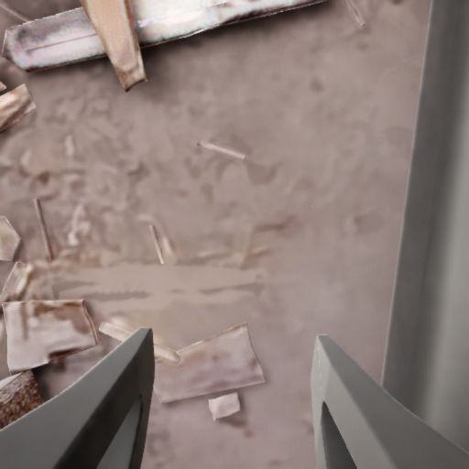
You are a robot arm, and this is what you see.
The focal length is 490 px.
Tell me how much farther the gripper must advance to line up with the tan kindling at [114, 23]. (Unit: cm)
17.3 centimetres ahead.

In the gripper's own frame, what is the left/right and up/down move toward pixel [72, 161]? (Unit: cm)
To line the gripper up with pixel [72, 161] in its own frame, it should move 8.9 centimetres to the left and 1.2 centimetres down.

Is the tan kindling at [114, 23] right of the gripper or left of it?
I'd say left.

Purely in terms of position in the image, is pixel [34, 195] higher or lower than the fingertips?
In the image, pixel [34, 195] appears higher than the fingertips.

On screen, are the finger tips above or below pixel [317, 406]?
The finger tips appear above pixel [317, 406] in the picture.

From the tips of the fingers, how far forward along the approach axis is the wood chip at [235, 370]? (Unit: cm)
The wood chip at [235, 370] is 11.1 centimetres ahead.

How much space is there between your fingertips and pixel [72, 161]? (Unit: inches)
roughly 7.1 inches

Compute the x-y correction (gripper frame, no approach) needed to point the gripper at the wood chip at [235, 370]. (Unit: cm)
Go 0.2 centimetres to the left and 11.4 centimetres down.

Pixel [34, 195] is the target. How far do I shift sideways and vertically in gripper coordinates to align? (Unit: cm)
The alignment correction needed for pixel [34, 195] in the gripper frame is 10.9 centimetres to the left and 2.8 centimetres down.

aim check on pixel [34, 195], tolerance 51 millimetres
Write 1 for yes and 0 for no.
0

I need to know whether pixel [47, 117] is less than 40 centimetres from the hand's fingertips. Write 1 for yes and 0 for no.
1

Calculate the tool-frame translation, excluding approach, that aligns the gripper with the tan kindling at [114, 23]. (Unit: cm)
To line the gripper up with the tan kindling at [114, 23] in its own frame, it should move 6.3 centimetres to the left and 5.4 centimetres up.

